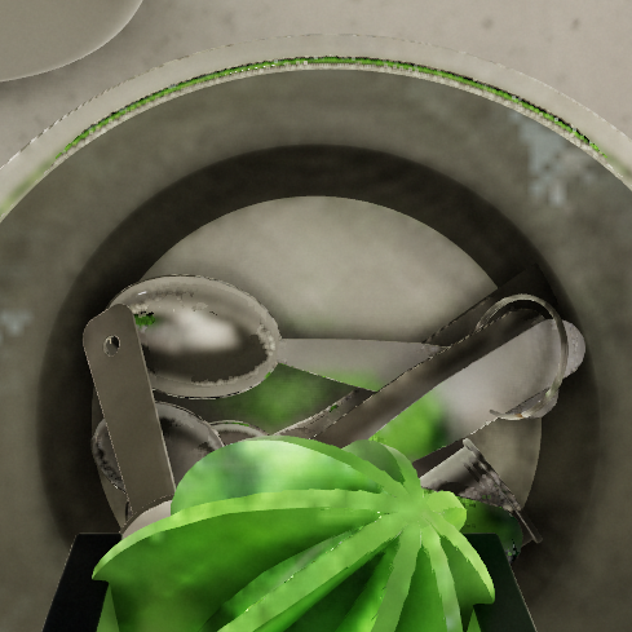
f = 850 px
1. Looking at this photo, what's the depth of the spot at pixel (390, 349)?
9.4in
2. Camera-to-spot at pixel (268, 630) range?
3.9in
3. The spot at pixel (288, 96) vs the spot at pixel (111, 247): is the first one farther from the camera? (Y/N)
N
